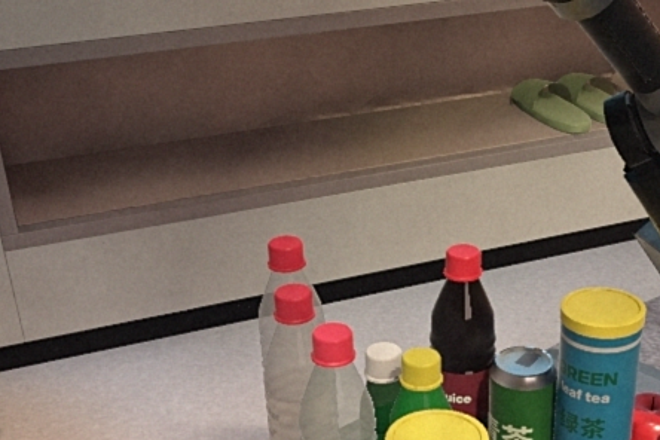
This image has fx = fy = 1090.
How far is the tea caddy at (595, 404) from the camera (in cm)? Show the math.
Actual size ≈ 6.4 cm
Opposite edges: (556, 402), (634, 407)
Size in pixels = sqrt((634 - 556)^2 + (407 - 402)^2) = 78 px
Depth = focal length * actual size / size in pixels = 1090 * 6.4 / 78 = 89.4 cm
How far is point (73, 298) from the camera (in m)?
1.895
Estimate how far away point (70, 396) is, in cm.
185.3
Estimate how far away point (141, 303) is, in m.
1.952
